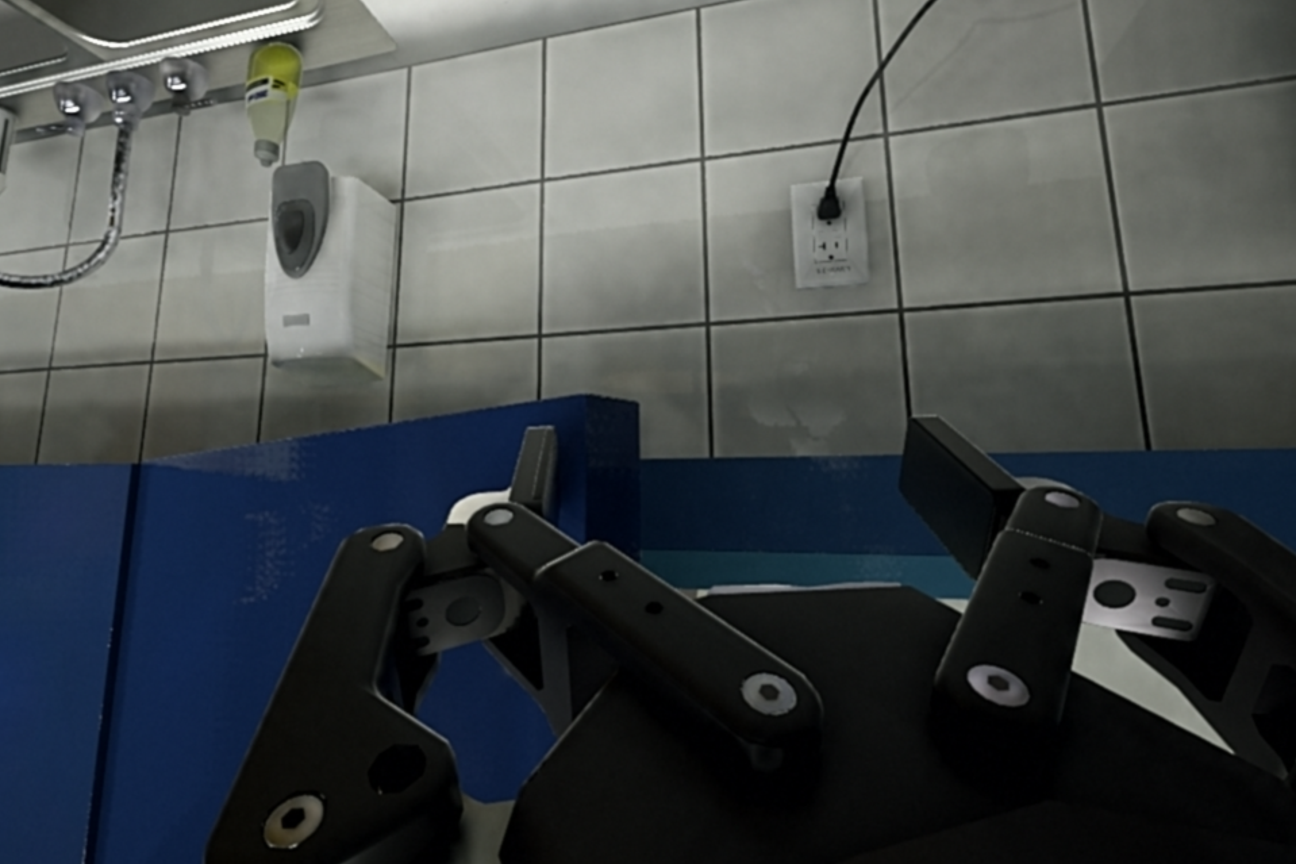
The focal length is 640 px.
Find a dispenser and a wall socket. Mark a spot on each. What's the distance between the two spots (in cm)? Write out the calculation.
Dispenser: at (303, 203), depth ≈ 76.5 cm
Wall socket: at (839, 250), depth ≈ 69.3 cm
Gap across the image ≈ 61.7 cm
Depth gap = 76.5 − 69.3 = 7.2 cm
Distance = √(gap across the image² + depth gap²) = √(61.7² + 7.2²) = 62.1 cm
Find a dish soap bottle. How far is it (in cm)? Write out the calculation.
Location: (268, 84)
Edge pixels: (264, 139), (278, 42)
Apparent span = √((278 − 264)² + (139 − 42)²) = 98 px
Real span ≈ 13.1 cm
Depth = focal length × real span ÷ apparent span = 640 × 13.1 ÷ 98 = 85.6 cm
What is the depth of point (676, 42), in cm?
79.2
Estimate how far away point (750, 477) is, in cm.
35.5
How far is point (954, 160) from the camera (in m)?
0.685
